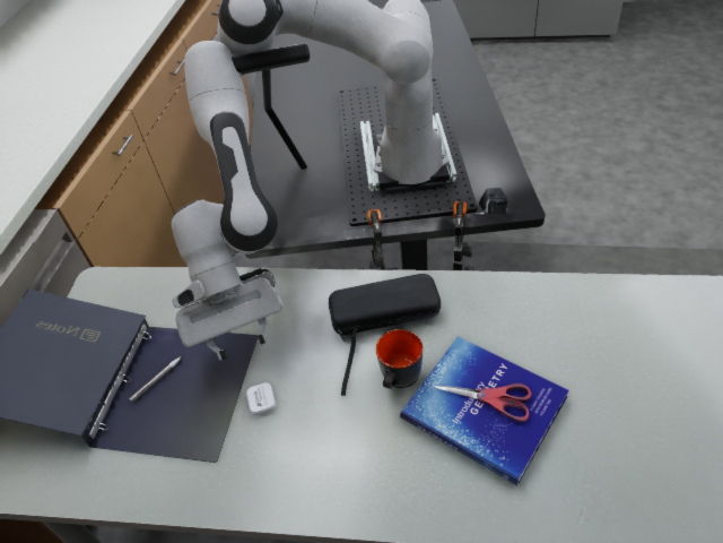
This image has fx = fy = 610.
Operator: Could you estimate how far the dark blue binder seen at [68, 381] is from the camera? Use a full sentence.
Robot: The photo places the dark blue binder seen at [68, 381] at a depth of 1.19 meters.
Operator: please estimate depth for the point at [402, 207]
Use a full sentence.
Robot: The camera is separated from the point at [402, 207] by 1.45 meters.
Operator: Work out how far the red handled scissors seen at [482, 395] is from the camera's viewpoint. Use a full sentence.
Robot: The range from the camera to the red handled scissors seen at [482, 395] is 1.11 meters.
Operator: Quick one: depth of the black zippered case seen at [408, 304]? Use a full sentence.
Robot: From the lens, the black zippered case seen at [408, 304] is about 1.25 meters away.
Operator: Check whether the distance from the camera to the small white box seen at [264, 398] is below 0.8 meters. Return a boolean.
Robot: false
